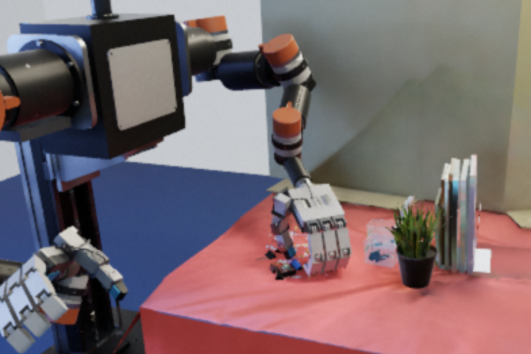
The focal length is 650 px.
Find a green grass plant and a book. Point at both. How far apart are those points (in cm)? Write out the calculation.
Green grass plant: pixel (418, 262), depth ≈ 140.3 cm
Book: pixel (456, 211), depth ≈ 145.5 cm
Gap across the image ≈ 14.3 cm
Depth gap = 145.5 - 140.3 = 5.2 cm
Distance = √(gap across the image² + depth gap²) = √(14.3² + 5.2²) = 15.2 cm
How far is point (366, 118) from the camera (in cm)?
195.8
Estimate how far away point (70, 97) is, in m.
1.319
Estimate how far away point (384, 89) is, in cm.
190.1
